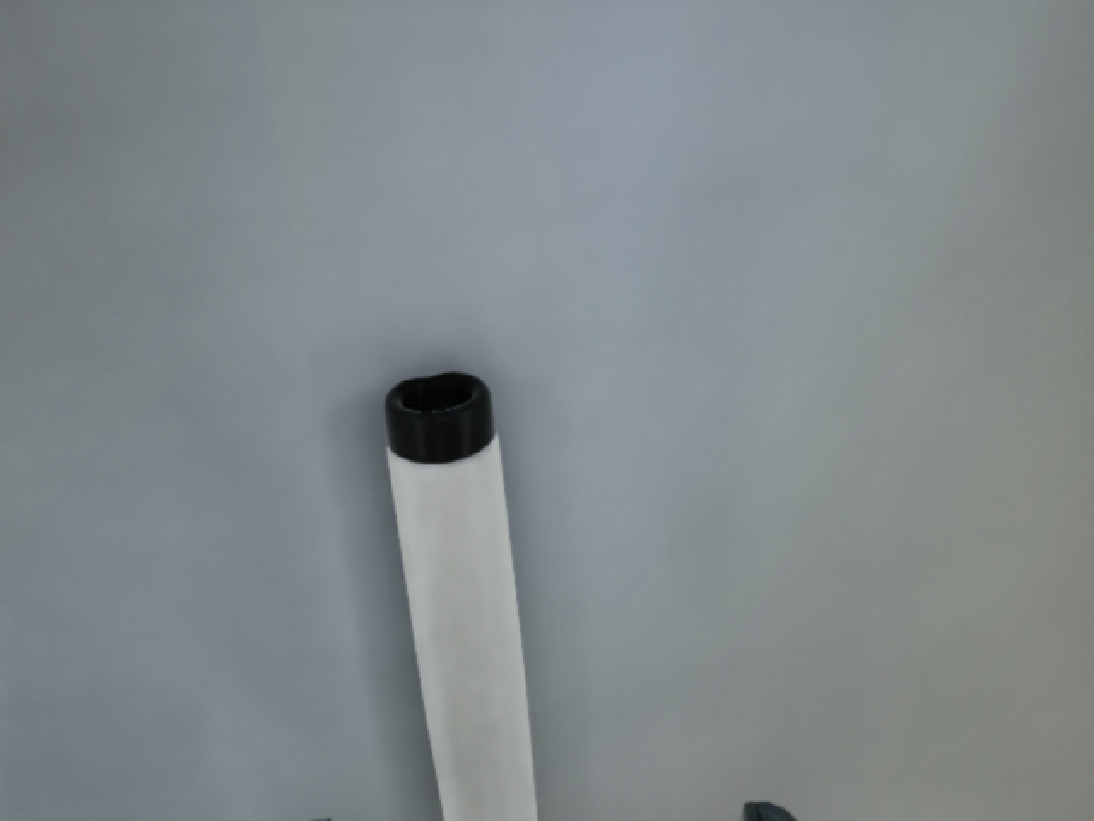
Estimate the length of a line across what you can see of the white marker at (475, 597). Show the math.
True size ≈ 1.1 cm
Endpoints: (409, 605), (515, 593)
Size in the image = √((515 − 409)² + (605 − 593)²) = 107 px
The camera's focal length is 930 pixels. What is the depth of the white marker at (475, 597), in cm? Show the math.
Depth = focal length × true size / size in the image = 930 × 1.1 / 107 = 9.6 cm
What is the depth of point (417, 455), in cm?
8.3
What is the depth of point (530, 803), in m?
0.108
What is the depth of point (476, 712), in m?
0.096
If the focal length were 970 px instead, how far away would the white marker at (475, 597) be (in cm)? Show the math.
Depth = focal length × true size / size in the image = 970 × 1.1 / 107 = 10.0 cm
